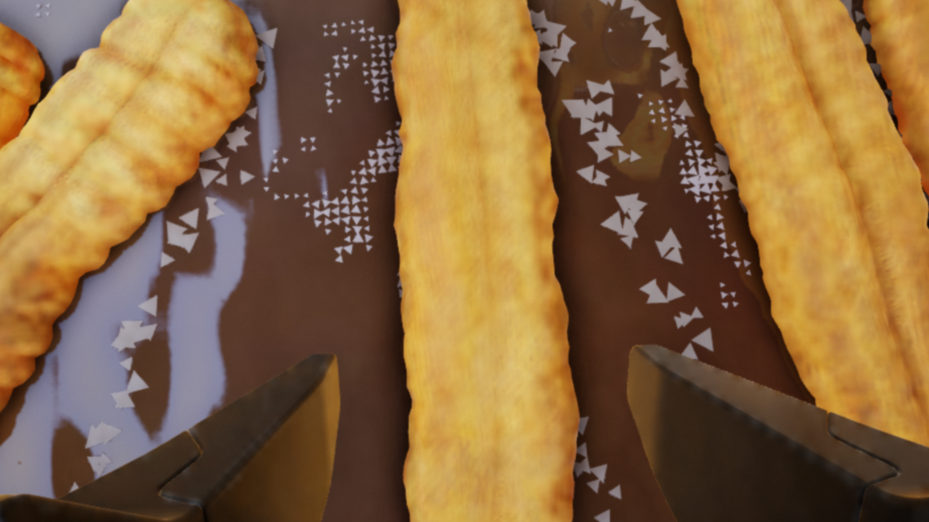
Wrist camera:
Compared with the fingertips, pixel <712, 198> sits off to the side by 7.9 cm to the right.
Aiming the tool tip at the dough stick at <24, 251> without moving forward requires 12.2 cm to the left and 0.1 cm up.
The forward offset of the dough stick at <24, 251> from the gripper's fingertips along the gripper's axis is 7.3 cm.
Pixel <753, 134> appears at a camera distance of 18.6 cm.
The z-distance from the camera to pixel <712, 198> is 19.5 cm.
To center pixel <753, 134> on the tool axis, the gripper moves 8.7 cm to the right and 3.2 cm up.
